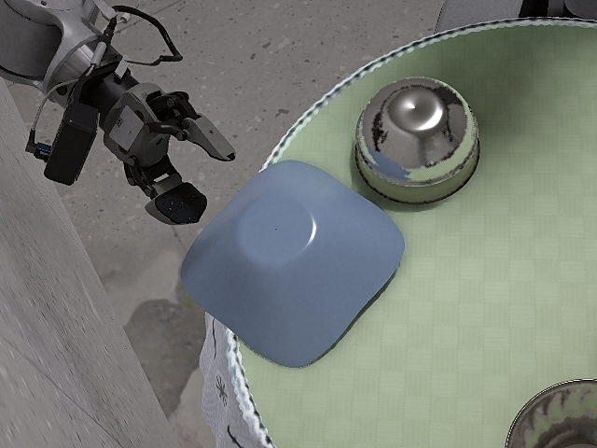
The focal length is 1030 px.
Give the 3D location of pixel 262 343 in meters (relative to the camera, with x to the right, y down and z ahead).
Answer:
(-0.034, 0.112, 0.970)

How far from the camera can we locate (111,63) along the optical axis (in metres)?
0.966

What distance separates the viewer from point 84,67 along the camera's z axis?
3.111ft

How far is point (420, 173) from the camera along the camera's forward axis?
0.989 meters

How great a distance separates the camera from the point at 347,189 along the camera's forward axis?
1.028 metres

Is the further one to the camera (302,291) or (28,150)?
(302,291)

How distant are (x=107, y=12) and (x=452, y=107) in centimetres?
33.8

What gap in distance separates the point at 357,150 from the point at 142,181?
23.2 centimetres

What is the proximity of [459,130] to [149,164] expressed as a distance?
0.297m

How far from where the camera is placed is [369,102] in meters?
1.020

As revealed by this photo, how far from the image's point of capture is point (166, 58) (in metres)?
0.964

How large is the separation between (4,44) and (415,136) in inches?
15.76

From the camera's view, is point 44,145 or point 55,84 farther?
point 55,84

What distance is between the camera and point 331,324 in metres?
0.962

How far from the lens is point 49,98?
981 mm

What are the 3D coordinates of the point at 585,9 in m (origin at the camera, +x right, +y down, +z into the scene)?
(0.370, -0.276, 1.326)
